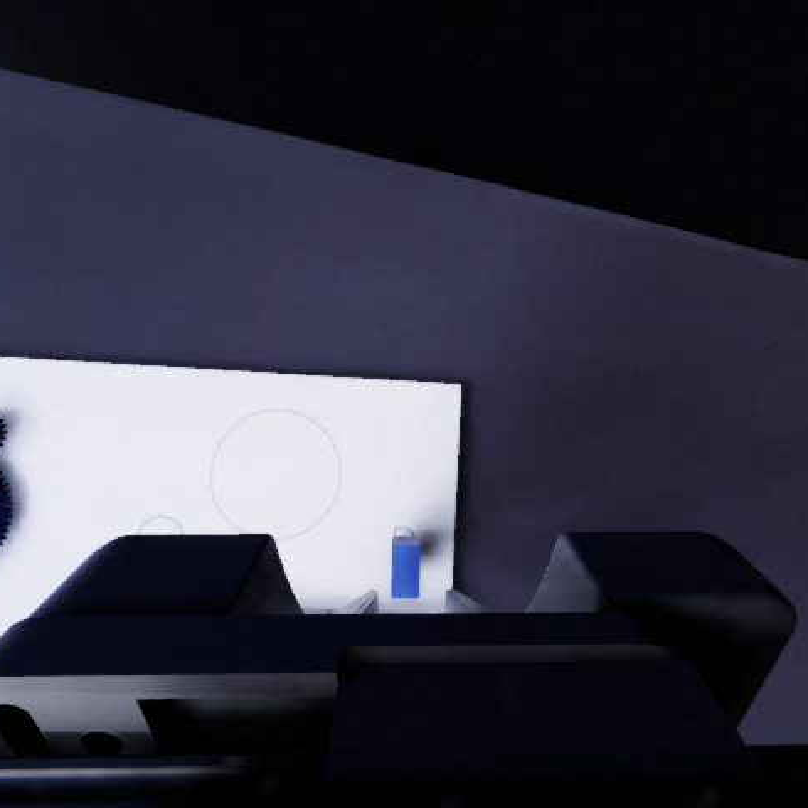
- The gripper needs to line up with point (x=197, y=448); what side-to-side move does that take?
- 0.104 m to the left
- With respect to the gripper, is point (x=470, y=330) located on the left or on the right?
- Right
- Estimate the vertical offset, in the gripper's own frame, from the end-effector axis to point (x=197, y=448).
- 0.030 m up
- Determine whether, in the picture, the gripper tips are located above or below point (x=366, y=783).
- Above
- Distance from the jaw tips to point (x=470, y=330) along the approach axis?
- 0.099 m
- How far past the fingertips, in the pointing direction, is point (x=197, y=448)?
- 0.062 m
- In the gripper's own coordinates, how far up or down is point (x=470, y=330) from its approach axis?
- 0.079 m up
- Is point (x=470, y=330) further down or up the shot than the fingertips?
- Up
